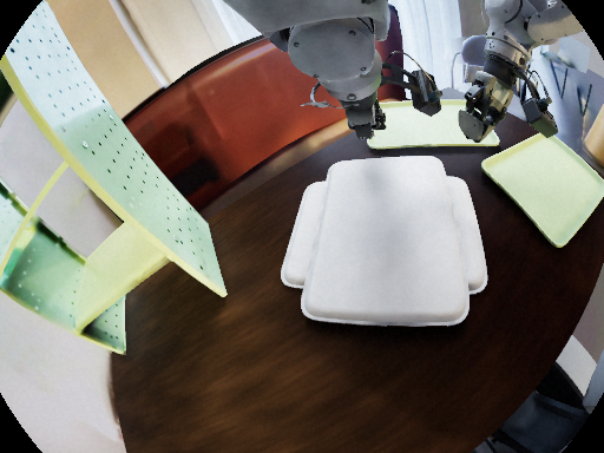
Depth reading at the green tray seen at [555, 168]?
About 27.8 cm.
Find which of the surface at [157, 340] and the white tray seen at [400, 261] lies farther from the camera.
The surface at [157, 340], it's more distant.
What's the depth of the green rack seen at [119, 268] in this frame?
Estimated at 30.8 cm.
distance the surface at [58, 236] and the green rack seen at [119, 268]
The distance is about 22.6 cm.
